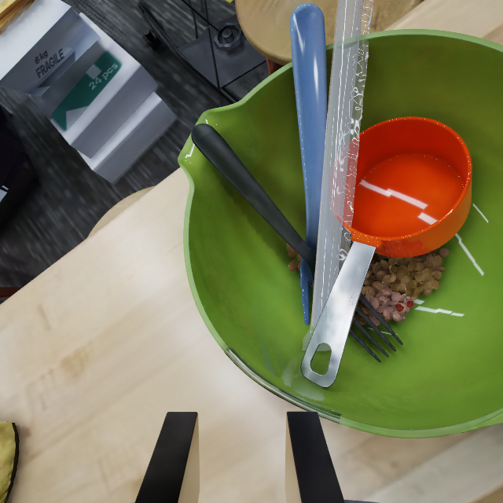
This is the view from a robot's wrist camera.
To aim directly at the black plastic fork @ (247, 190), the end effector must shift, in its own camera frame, up.
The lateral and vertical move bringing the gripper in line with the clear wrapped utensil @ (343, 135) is 5 cm to the right and 9 cm up.
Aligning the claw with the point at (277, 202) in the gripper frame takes 2 cm to the right and 5 cm up.
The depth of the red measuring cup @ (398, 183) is 25 cm.
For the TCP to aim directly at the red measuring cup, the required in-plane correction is 9 cm to the right and 6 cm up.
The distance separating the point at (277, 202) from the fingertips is 19 cm.
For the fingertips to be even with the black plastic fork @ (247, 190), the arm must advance 15 cm.
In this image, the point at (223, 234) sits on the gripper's left.
